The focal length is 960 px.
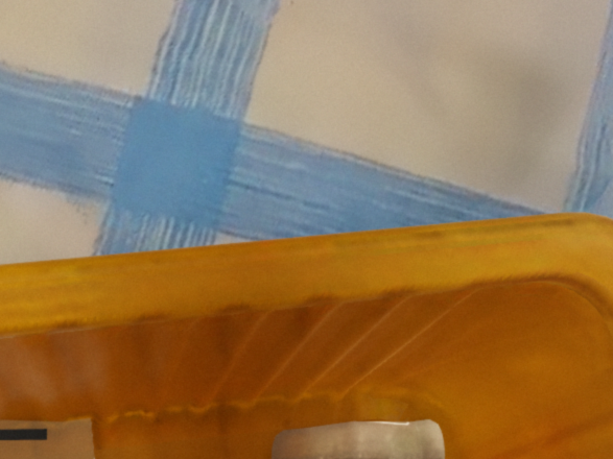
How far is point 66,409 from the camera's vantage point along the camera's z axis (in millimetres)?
221

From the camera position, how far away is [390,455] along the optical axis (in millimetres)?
229

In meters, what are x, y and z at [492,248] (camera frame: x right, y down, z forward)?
(0.035, 0.004, 0.182)

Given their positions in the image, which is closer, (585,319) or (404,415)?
(585,319)

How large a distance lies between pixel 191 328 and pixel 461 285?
5.2cm

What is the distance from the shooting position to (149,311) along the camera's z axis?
0.566 ft

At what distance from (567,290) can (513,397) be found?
36 millimetres

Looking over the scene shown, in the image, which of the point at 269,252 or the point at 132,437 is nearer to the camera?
the point at 269,252

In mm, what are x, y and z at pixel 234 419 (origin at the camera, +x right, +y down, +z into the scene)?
(-18, 47, 234)

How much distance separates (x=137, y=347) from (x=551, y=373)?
0.087 meters

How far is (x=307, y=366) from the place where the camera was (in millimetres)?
217

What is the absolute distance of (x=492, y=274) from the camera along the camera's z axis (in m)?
0.181

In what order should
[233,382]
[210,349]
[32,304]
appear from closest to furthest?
[32,304]
[210,349]
[233,382]

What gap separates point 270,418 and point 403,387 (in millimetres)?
34

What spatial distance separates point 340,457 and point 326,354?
0.111 feet

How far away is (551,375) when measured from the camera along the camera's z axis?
202 mm

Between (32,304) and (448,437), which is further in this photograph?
(448,437)

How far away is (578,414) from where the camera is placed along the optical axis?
198 millimetres

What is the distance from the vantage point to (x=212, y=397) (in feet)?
0.736

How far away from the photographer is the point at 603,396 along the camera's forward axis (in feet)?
0.628

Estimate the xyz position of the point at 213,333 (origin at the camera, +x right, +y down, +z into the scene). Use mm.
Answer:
(-18, 21, 188)

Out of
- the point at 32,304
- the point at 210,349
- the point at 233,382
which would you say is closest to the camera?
the point at 32,304

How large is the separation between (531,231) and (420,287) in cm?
2.4
